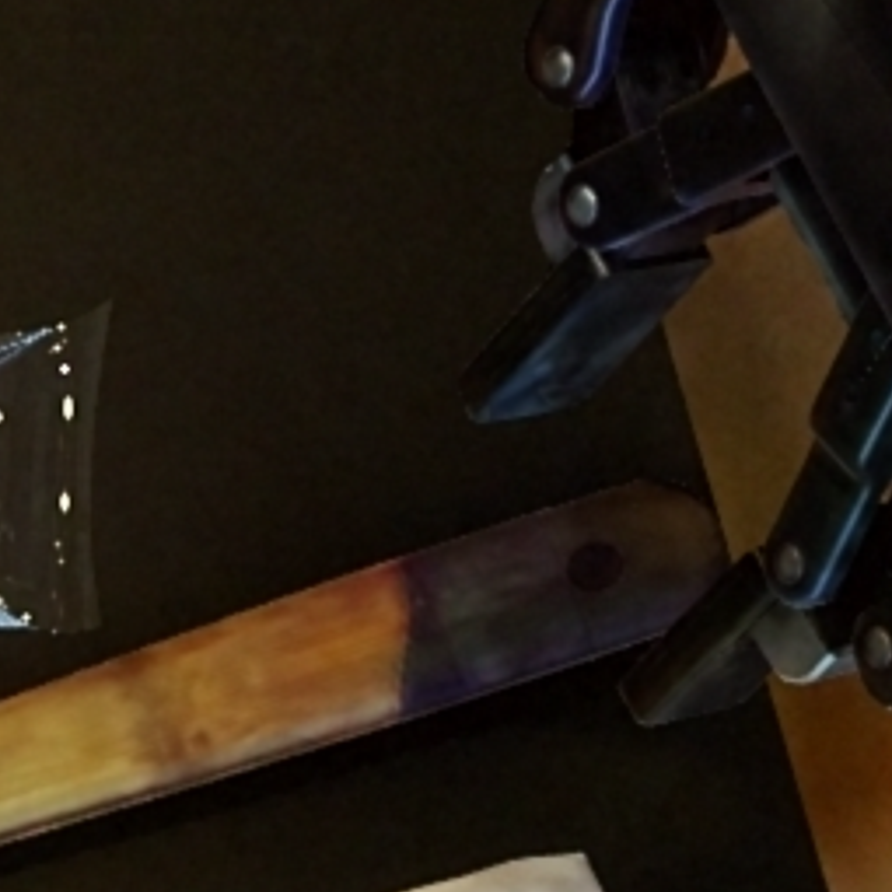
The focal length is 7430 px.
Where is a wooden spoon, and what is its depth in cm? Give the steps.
Position in the image: (501, 603)
Edges: (183, 633), (230, 775)
Size in pixels = √((230 - 183)² + (775 - 633)²) = 150 px
True size ≈ 2.2 cm
Distance from the camera = focal length · true size / size in pixels = 7430 · 2.2 / 150 = 109.0 cm
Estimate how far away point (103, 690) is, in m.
1.064
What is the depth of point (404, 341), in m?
1.105
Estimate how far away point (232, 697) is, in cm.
106.7
